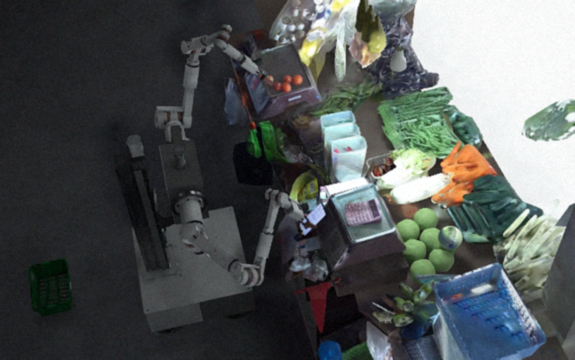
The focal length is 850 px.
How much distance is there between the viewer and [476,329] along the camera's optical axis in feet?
10.645

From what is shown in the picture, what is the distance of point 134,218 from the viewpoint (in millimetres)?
4105

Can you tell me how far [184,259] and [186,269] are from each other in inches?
2.49

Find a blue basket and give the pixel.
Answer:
(485,310)

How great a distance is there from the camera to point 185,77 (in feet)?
13.482

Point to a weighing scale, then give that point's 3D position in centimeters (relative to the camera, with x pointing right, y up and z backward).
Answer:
(333, 242), at (19.8, -26.7, -364.9)

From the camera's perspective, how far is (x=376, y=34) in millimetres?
3654

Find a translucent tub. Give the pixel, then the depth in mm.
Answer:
[347, 161], 3925 mm

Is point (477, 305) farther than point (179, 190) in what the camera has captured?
No

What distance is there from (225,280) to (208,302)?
14.7cm

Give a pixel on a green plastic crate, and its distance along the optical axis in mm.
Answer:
(57,265), 4904 mm

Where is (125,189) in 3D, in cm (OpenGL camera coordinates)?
(-74.6, -4.3, -392.6)

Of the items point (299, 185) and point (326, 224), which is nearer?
point (326, 224)

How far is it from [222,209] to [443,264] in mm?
1462

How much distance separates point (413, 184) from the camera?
3878 millimetres

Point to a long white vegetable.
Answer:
(428, 189)

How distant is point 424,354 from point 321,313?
462 millimetres

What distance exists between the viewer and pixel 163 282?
14.535 ft

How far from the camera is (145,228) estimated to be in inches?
163.95

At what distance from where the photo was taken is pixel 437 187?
12.797 feet

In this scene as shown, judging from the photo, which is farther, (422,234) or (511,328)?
(422,234)

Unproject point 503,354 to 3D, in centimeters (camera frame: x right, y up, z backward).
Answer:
(80.5, -64.7, -317.8)
